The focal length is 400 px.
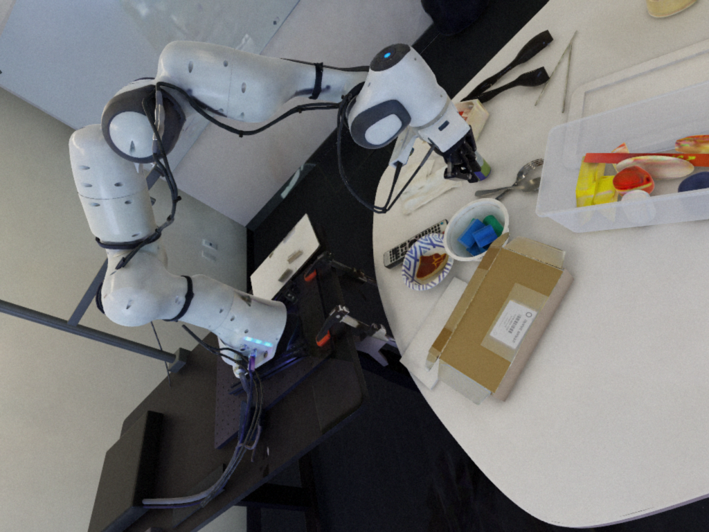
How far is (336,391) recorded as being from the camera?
0.823 m

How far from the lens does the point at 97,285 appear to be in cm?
123.5

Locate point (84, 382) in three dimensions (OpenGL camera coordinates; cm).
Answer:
(-127.9, -55.3, -189.4)

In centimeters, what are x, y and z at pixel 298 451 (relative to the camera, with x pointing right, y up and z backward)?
(-11.6, -38.4, -82.9)

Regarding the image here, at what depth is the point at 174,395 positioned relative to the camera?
137.2 centimetres

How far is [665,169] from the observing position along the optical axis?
68.4 centimetres

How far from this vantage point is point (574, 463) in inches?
23.92

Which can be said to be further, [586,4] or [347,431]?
[347,431]

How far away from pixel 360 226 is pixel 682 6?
194.8 centimetres

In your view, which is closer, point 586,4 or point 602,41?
point 602,41

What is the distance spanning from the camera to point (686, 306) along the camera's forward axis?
59.5 centimetres

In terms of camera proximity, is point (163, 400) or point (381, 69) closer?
point (381, 69)

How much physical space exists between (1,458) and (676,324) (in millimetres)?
2128

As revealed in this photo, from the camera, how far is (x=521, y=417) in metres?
0.690

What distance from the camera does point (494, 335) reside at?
72.5cm

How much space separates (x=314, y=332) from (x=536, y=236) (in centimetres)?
53.3

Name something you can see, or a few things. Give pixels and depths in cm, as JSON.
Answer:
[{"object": "cardboard box", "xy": [491, 339], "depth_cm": 72.6}, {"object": "spoon", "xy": [536, 181], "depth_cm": 87.8}, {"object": "board", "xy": [275, 264], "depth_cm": 122.0}, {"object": "dark flat box", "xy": [133, 461], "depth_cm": 123.7}]

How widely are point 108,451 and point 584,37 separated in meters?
1.934
